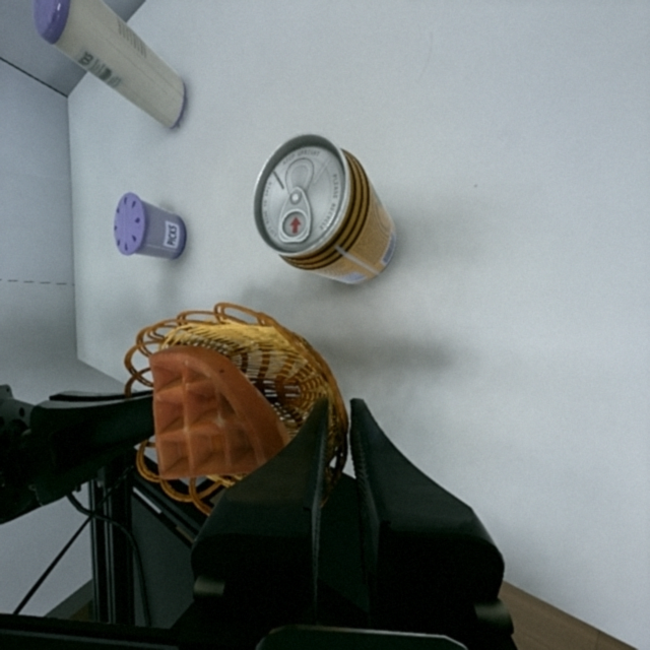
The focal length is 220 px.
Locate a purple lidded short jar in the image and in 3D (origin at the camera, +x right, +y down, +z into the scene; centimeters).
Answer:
[159,234], at (-20.5, -11.3, 27.4)

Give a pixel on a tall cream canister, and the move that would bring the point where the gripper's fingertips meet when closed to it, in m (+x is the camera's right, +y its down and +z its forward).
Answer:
(119, 58), offset (-0.221, -0.322, 0.115)

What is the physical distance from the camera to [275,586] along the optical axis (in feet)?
0.144

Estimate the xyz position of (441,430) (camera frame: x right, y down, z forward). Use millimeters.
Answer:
(89, 80, 169)

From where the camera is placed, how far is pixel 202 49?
0.271 meters

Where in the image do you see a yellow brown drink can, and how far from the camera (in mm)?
(335,204), 99 mm

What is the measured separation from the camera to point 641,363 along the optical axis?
0.121 metres

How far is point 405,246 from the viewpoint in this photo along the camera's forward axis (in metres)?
0.174

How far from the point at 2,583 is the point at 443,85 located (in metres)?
1.115

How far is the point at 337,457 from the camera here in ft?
0.329

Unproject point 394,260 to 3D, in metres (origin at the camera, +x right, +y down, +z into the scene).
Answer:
(0.056, -0.052, 0.178)

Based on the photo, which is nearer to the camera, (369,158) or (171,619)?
(369,158)

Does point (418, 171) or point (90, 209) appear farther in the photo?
point (90, 209)

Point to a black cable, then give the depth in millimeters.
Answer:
(135, 545), 368 millimeters

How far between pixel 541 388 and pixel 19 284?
0.834 m

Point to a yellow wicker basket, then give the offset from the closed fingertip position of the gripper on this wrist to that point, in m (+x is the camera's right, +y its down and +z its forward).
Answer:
(232, 329), offset (-0.065, -0.043, 0.022)

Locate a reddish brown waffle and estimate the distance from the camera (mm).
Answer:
(200, 424), 122 mm

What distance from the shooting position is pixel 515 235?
14.2 centimetres

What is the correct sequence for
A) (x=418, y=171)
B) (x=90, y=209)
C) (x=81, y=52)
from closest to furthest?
(x=418, y=171), (x=81, y=52), (x=90, y=209)

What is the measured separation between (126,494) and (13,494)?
35.2 centimetres

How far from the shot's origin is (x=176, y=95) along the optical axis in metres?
0.277

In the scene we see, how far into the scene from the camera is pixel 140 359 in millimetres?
388

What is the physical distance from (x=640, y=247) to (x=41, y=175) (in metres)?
0.872
